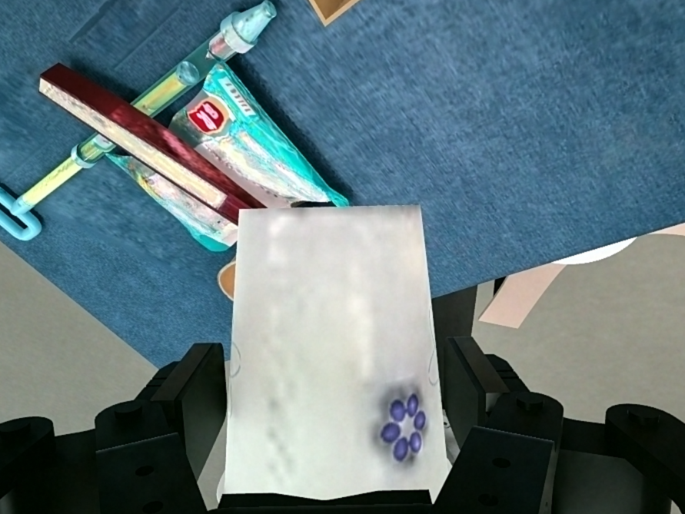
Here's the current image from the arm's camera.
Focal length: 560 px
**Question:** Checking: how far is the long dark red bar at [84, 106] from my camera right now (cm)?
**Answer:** Approx. 52.5 centimetres.

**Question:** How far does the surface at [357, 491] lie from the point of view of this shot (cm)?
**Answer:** Approx. 13.1 centimetres.

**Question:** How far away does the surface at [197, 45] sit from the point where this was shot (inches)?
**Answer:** Approx. 19.9 inches.

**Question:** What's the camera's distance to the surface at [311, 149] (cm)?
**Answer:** Approx. 55.1 centimetres.

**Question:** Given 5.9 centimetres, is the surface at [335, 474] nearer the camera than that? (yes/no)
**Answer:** No.

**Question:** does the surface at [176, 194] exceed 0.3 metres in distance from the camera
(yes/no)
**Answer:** Yes.

